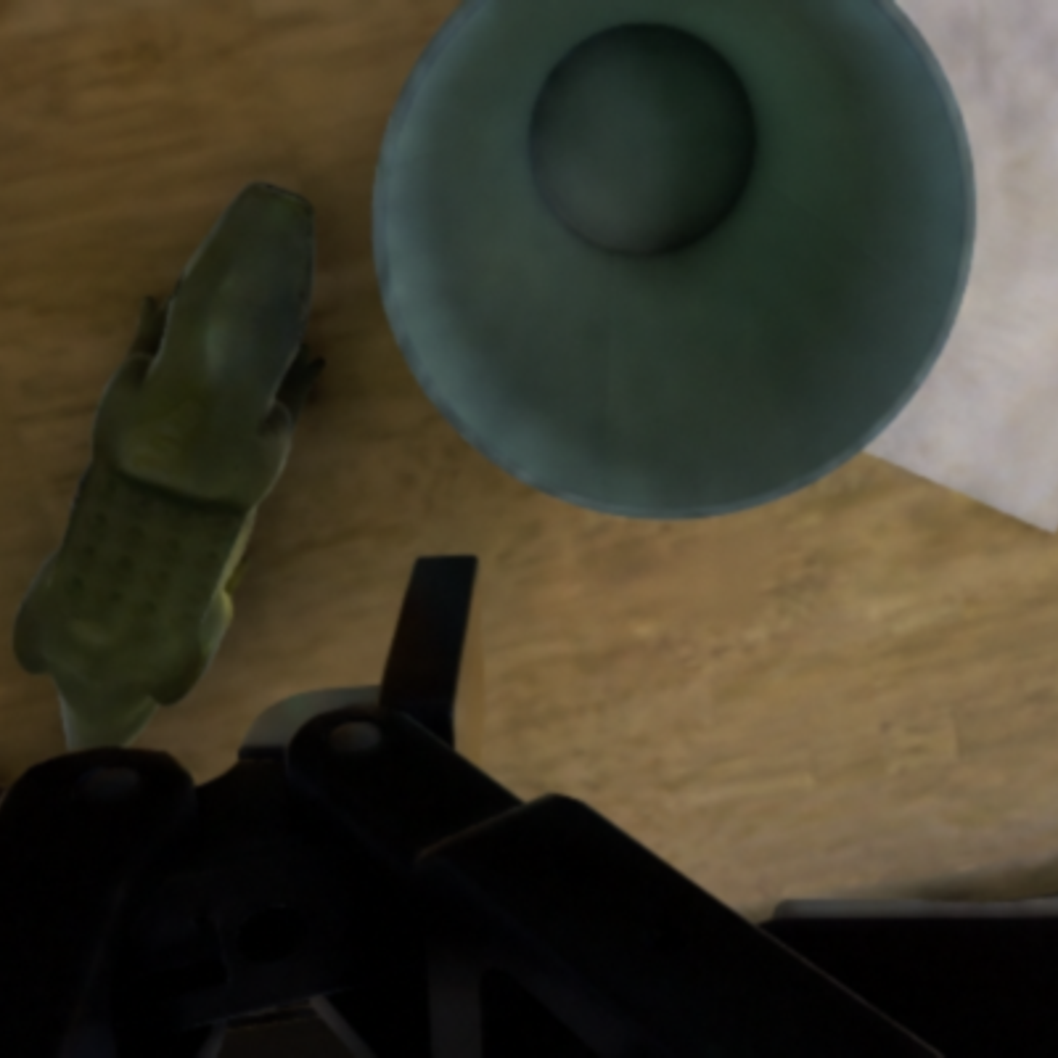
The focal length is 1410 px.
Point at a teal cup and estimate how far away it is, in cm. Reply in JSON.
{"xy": [784, 226], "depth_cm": 29.3}
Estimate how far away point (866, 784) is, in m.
0.40
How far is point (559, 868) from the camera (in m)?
0.09
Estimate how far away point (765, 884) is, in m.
0.41
